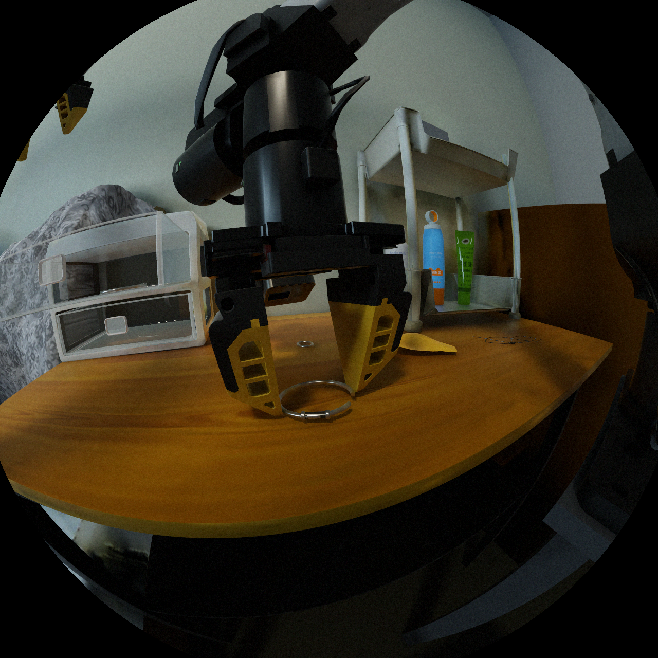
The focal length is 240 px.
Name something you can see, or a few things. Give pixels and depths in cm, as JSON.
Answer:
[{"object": "yellow cloth", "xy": [422, 340], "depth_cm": 24.3}, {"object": "white shelf rack", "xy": [410, 160], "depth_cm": 26.6}, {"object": "green cream tube", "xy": [464, 270], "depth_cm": 43.8}, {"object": "large silver open ring", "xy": [296, 415], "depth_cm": 12.7}, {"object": "clear plastic drawer organizer", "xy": [137, 287], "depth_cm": 13.4}]

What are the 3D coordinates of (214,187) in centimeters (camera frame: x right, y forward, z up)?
(-8.3, 14.3, 10.2)

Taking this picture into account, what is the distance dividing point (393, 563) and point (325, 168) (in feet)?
1.490

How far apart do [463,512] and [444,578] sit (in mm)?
436

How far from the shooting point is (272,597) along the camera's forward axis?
7.07 inches

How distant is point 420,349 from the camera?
222 millimetres

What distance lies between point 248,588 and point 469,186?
2.660 feet

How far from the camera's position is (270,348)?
0.106 metres

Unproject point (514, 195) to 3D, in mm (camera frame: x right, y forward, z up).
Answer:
(357, 325, 257)

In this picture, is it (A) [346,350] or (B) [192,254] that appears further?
(B) [192,254]

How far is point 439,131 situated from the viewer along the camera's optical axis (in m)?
0.411

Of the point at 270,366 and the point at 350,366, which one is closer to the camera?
the point at 270,366

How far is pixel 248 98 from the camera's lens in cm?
9.3

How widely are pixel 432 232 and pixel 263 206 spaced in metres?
0.404

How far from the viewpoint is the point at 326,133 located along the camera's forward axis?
8.6cm

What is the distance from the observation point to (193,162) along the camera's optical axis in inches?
4.89

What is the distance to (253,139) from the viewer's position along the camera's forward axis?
9.7 centimetres

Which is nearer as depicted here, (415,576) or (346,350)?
(346,350)
